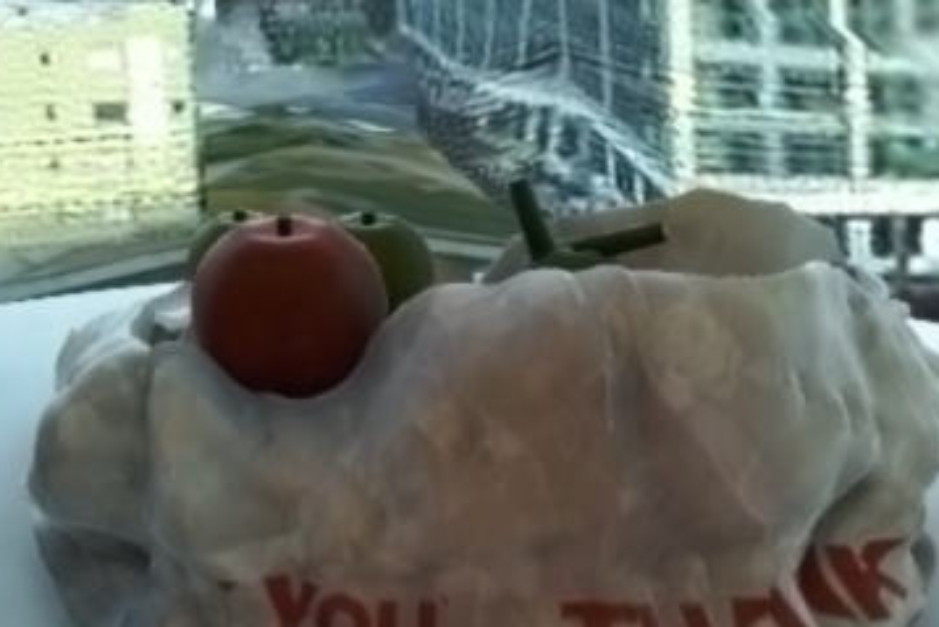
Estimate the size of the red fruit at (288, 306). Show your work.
Real span ≈ 6.2 cm
Endpoints: (204, 255), (364, 352)
Span in the image = √((364 − 204)² + (352 − 255)²) = 187 px
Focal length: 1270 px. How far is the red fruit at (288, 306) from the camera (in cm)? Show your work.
Depth = focal length × real span / span in the image = 1270 × 6.2 / 187 = 42.1 cm
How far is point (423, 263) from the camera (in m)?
0.476
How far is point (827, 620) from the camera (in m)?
0.388
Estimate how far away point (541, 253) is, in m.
0.470
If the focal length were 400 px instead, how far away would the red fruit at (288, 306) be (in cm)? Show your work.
Depth = focal length × real span / span in the image = 400 × 6.2 / 187 = 13.3 cm
